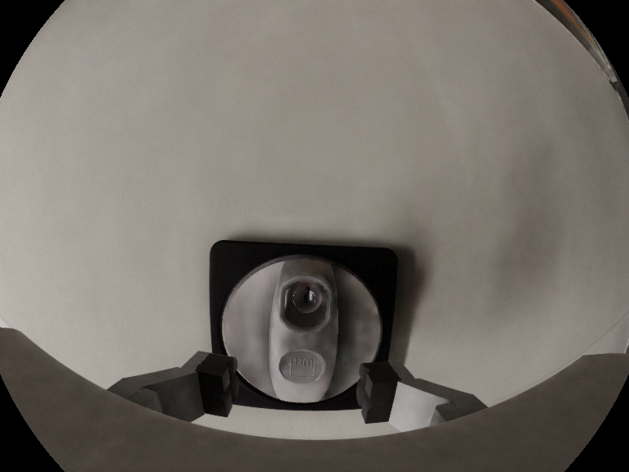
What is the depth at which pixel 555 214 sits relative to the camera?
4.59 inches

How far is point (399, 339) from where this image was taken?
0.107 m

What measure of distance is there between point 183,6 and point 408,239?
0.813 ft

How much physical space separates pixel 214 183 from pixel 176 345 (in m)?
0.087

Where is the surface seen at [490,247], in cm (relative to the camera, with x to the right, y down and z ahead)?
(10.2, 0.7, 11.2)

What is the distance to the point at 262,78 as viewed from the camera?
109mm

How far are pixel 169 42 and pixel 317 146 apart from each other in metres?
0.143

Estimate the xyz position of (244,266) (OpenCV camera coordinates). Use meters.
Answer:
(-0.031, 0.013, 0.100)

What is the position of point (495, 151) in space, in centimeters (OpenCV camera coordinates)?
(11.7, -5.5, 11.5)

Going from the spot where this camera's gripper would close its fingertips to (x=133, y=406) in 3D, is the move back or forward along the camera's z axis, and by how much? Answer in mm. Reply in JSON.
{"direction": "back", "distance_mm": 51}

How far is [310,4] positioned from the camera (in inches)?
4.45

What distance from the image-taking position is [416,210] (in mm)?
110

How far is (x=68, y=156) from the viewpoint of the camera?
100 mm

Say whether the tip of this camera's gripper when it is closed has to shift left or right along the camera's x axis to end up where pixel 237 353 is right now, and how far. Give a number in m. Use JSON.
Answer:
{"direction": "left", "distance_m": 0.030}

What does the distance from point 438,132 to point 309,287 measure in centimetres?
10.9

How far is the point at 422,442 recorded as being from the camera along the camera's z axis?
0.025 metres

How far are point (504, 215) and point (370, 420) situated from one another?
13.4 centimetres

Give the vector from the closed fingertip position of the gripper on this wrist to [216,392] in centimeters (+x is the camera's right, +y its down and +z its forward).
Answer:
(-2.4, -0.4, -2.0)

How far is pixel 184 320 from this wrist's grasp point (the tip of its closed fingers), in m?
0.065

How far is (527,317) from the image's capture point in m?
0.112

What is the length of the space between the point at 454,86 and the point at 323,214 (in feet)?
0.412

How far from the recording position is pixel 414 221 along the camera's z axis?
110mm
